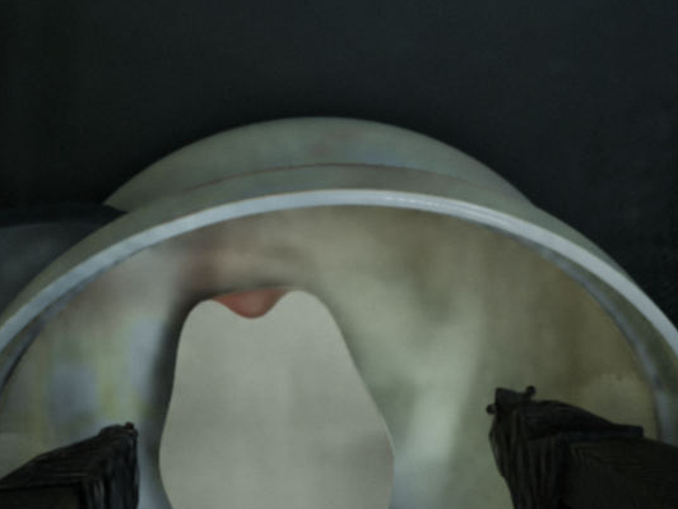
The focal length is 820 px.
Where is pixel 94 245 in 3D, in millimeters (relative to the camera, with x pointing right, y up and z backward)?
(-30, 1, -99)

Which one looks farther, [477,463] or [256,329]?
[477,463]

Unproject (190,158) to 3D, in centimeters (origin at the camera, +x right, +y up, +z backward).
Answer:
(-2.3, 1.5, -12.8)

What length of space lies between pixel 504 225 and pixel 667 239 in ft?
0.28

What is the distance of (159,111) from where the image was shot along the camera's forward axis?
14.8 centimetres

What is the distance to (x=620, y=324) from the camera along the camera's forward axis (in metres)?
0.12

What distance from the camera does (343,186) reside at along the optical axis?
0.10 metres

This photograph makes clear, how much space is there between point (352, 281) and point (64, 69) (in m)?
0.07

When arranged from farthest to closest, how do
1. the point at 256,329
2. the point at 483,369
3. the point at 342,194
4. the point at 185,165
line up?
the point at 483,369
the point at 256,329
the point at 185,165
the point at 342,194

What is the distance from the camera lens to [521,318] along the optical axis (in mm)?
168

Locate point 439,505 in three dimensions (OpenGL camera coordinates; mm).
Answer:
(22, -56, -185)

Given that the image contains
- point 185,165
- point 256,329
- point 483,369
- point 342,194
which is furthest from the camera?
point 483,369

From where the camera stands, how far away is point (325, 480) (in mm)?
152

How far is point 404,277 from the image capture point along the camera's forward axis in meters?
0.16

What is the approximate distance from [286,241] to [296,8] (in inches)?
1.71

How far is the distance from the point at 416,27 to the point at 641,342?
66 mm

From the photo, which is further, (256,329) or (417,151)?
(256,329)

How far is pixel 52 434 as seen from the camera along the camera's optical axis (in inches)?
6.26

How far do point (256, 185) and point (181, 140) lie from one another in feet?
0.19

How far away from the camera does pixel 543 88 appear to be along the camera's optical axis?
15.2 centimetres

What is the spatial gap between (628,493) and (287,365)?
6.9 cm

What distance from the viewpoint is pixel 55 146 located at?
0.488 ft

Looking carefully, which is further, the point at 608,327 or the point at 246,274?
the point at 246,274
